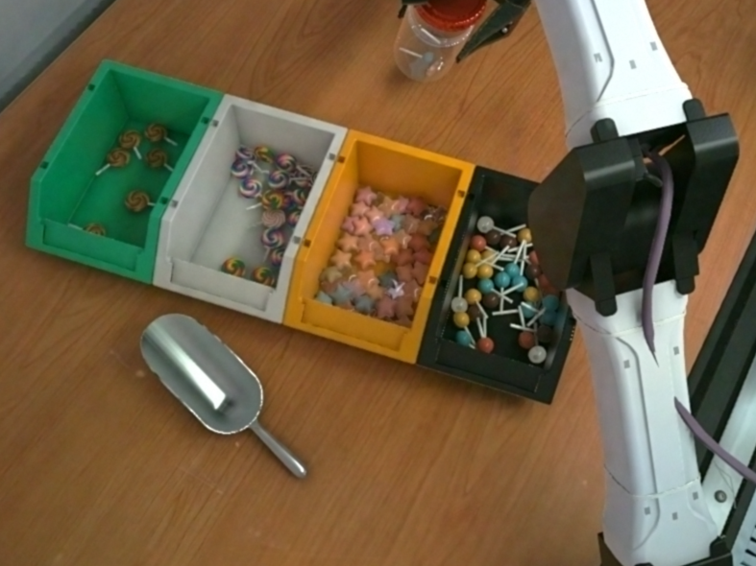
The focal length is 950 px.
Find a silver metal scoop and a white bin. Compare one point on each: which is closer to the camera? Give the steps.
Silver metal scoop: pixel (179, 338), depth: about 80.4 cm
White bin: pixel (207, 239), depth: about 88.7 cm
Comparison: 80.4 < 88.7
Closer to the camera: silver metal scoop
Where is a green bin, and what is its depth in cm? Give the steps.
Location: (50, 207)
Edges: (79, 261), (151, 73)
Apparent size = sqrt((151 - 79)^2 + (261 - 73)^2) = 201 px
Actual size: about 18.6 cm
Distance = focal length * actual size / apparent size = 950 * 18.6 / 201 = 87.9 cm
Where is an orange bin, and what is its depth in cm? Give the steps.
Location: (442, 180)
Edges: (345, 343), (405, 145)
Apparent size = sqrt((405 - 345)^2 + (343 - 145)^2) = 207 px
Actual size: about 18.6 cm
Distance = focal length * actual size / apparent size = 950 * 18.6 / 207 = 85.4 cm
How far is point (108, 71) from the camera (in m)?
0.884
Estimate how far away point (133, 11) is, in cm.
102.0
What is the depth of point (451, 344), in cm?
80.5
